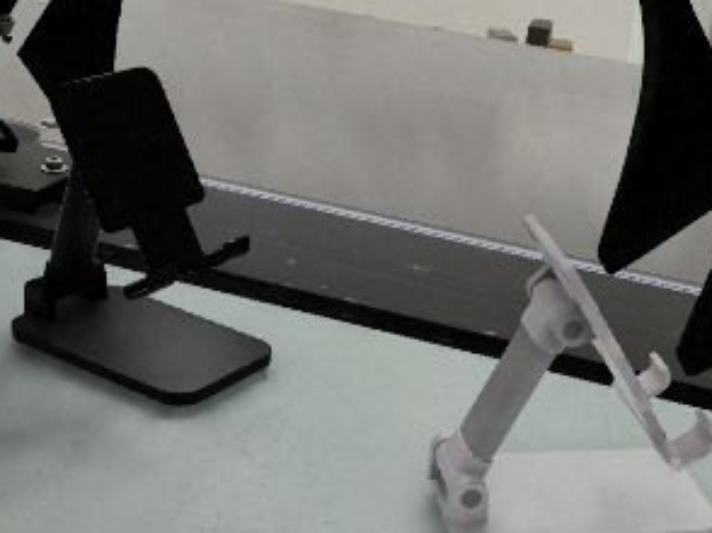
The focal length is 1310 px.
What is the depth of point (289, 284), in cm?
69.4
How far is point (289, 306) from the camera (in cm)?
68.5
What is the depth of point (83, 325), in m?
0.623
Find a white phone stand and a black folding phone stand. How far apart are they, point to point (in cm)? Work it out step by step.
White phone stand: pixel (599, 512), depth ≈ 51.6 cm
Black folding phone stand: pixel (127, 165), depth ≈ 57.6 cm
Offset across the image ≈ 24.8 cm
Depth offset = 57.6 - 51.6 = 6.0 cm
Total distance = sqrt(offset across the image^2 + depth offset^2) = sqrt(24.8^2 + 6.0^2) = 25.5 cm
